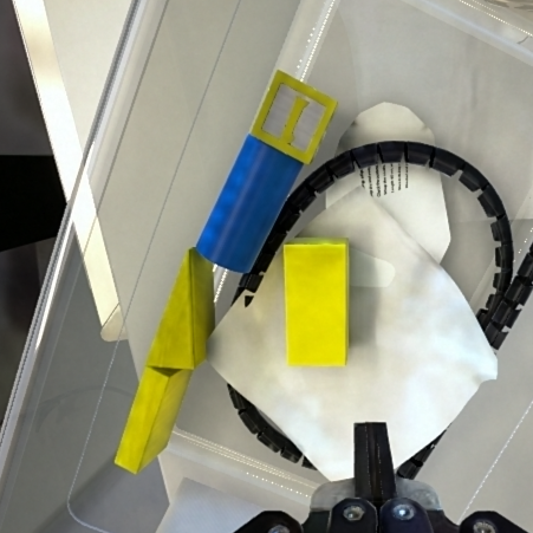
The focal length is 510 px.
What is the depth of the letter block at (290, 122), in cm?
21.4
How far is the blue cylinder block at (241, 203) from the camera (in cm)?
22.7
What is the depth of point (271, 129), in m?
0.223
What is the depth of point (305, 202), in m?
0.250
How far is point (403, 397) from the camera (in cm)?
26.9
